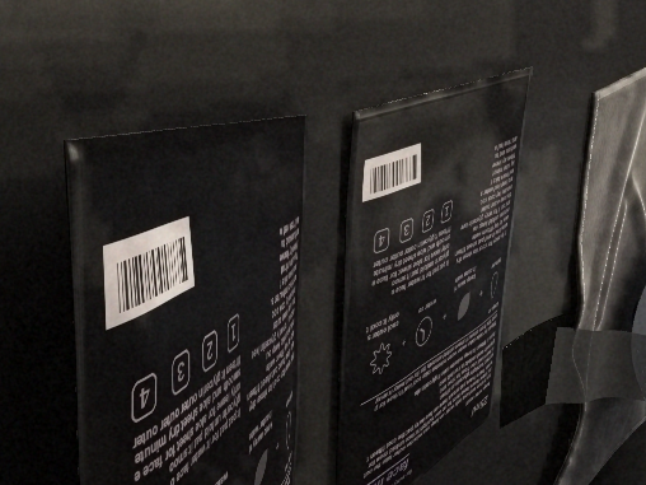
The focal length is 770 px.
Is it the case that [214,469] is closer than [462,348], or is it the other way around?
[214,469]

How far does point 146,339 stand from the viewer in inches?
5.45

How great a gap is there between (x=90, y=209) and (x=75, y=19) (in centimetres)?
6.8

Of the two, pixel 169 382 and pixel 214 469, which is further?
pixel 214 469

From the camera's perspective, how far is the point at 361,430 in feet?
0.989

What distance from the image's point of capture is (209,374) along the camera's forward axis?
0.560 ft

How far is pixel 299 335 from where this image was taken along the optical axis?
0.259 m

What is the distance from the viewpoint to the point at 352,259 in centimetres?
27.4

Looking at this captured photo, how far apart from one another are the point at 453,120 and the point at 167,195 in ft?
0.614

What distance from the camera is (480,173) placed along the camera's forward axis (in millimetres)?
339

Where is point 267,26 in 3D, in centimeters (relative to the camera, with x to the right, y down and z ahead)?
(-1.6, -5.9, 22.0)

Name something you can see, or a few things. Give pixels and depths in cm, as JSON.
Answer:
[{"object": "face mask packet", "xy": [412, 229], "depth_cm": 29.9}]

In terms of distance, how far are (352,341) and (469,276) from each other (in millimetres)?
88

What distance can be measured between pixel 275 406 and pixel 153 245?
102 millimetres

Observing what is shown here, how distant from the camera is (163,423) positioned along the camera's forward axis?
149 millimetres

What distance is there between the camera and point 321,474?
0.291 metres

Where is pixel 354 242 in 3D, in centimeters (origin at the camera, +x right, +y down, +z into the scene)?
(1.0, 0.0, 27.3)

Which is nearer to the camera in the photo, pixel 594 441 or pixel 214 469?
pixel 214 469
